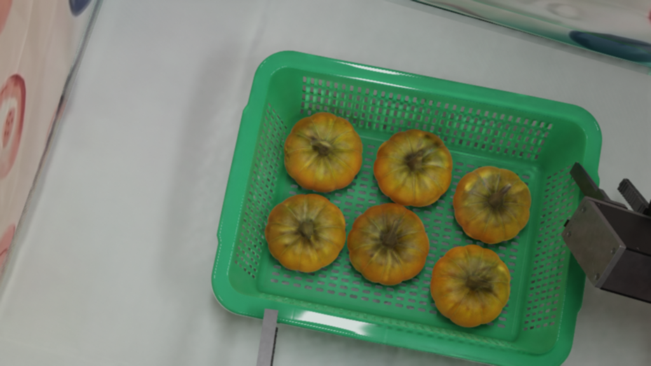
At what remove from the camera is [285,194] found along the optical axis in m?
1.256

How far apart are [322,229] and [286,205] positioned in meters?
0.044

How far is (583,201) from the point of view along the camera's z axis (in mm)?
1027

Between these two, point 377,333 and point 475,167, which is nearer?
point 377,333

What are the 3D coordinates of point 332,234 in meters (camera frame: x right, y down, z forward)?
(0.007, 0.050, 1.194)

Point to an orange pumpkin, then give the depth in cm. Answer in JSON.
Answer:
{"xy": [337, 156], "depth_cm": 121.5}

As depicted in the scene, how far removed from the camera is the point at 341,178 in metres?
1.215

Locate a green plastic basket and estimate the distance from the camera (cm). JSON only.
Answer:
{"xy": [557, 149], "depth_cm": 122.3}

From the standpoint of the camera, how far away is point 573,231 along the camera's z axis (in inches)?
40.54

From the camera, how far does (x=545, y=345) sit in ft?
3.760

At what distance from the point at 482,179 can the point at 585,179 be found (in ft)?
0.413

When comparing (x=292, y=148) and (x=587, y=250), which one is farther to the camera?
(x=292, y=148)

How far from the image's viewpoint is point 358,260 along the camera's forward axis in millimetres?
1196

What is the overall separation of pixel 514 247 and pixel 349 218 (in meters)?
0.172

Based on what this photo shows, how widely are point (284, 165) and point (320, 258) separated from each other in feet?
0.397

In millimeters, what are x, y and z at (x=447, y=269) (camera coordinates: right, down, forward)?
(119, 84, 1190)

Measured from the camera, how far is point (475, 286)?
3.872 ft

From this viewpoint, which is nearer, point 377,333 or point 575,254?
point 575,254

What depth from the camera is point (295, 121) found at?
127.3 cm
